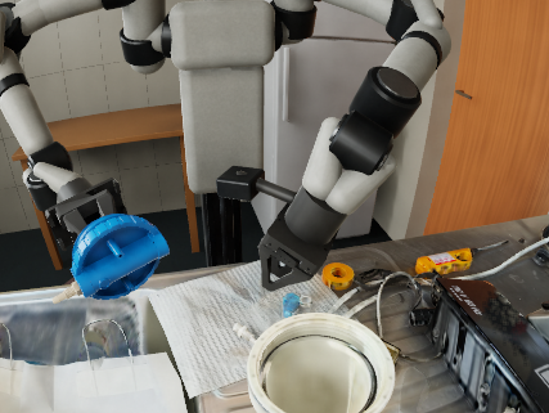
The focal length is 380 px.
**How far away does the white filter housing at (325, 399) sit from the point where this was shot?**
347 millimeters.

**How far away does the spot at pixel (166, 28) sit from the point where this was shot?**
632 millimeters.

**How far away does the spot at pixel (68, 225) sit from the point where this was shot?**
401 millimeters.

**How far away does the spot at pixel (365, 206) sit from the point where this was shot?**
2188 millimeters.

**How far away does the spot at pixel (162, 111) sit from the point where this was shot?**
2090 millimeters.

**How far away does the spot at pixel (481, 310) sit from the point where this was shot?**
438 millimeters.

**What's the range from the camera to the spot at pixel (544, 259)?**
663 millimeters.

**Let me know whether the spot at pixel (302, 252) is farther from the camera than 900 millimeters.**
No.

